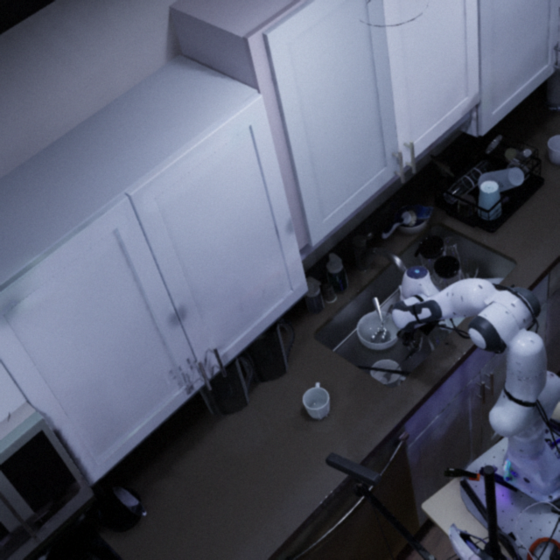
| d(the mug @ column 318, row 411, the white bowl @ column 373, row 330) | 0.54 metres |
| the white bowl @ column 373, row 330 z distance from camera | 3.40 metres |
| the surface at column 311, row 52 distance to camera | 2.34 metres |
| lens-to-mug @ column 318, row 411 distance | 2.97 metres |
| nearer of the surface at column 381, row 100 and the surface at column 367, row 547 | the surface at column 381, row 100 |
| the surface at column 348, row 525 distance from lens | 3.05 metres |
